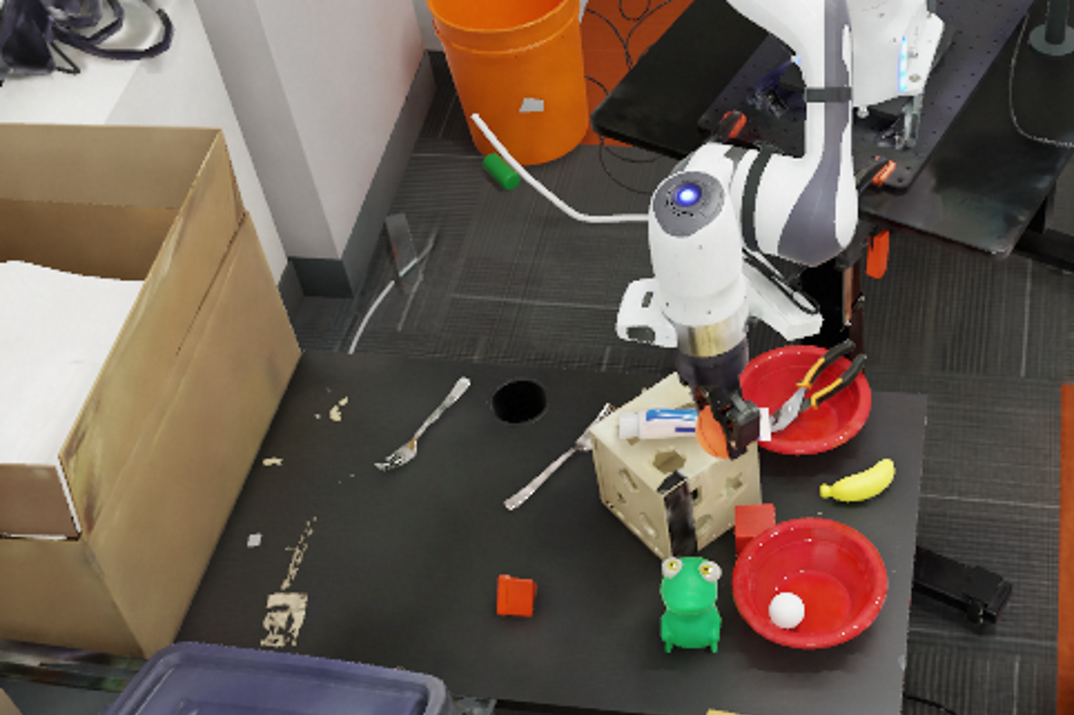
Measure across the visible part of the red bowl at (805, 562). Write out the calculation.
Real size ≈ 17.6 cm
Edges: (730, 583), (886, 583)
Size in pixels = 886 - 730 = 156 px
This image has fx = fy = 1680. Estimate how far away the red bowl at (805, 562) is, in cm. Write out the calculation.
Depth = focal length × real size / size in pixels = 1680 × 17.6 / 156 = 189.5 cm
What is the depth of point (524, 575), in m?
1.995
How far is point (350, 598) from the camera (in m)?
1.991
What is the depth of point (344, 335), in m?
3.317
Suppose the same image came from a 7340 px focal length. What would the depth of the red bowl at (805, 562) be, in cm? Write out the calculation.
Depth = focal length × real size / size in pixels = 7340 × 17.6 / 156 = 828.1 cm
